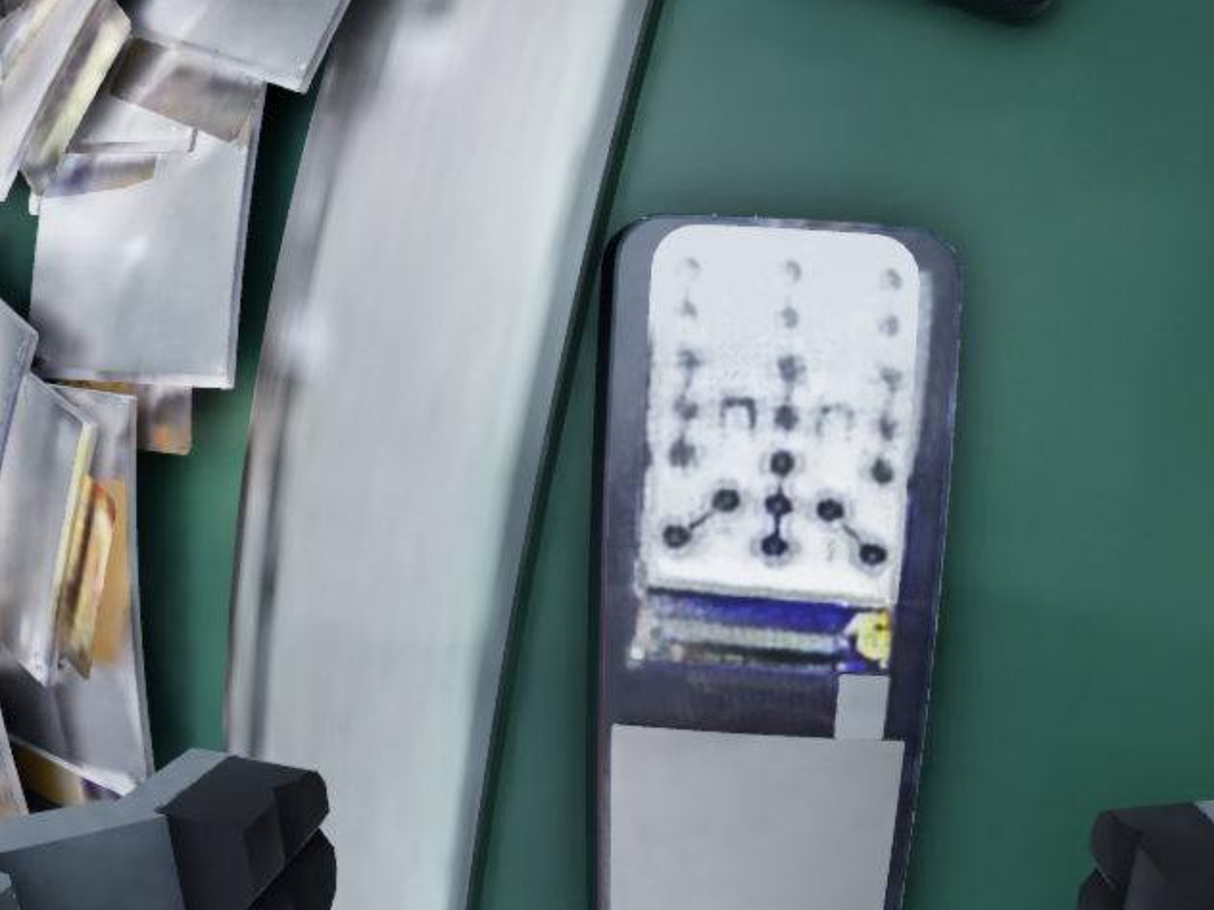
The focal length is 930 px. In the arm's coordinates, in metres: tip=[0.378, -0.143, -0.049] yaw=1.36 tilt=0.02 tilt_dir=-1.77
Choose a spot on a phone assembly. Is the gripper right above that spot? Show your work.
Phone assembly: pixel (725, 452)
Going straight down, the gripper lands at: (725, 709)
Offset right in the image ≈ -0.002 m
Offset up in the image ≈ 0.037 m
Image right, in the arm's axes = (cos(yaw), sin(yaw)) = (cos(1.36), sin(1.36)) = (0.209, 0.978)
Image up, in the arm's axes = (-sin(yaw), cos(yaw)) = (-0.978, 0.209)
Move = offset right × image right + offset up × image up = -0.002 × (0.209, 0.978) + 0.037 × (-0.978, 0.209) = (-0.037, 0.006) m
Target = tip + move = (0.378, -0.143) + (-0.037, 0.006) = (0.341, -0.137) m
Length of the move = √((-0.037)² + 0.006²) = 0.037 m
Lined up (within 0.02 m)? 0.037 ≥ 0.02, so no
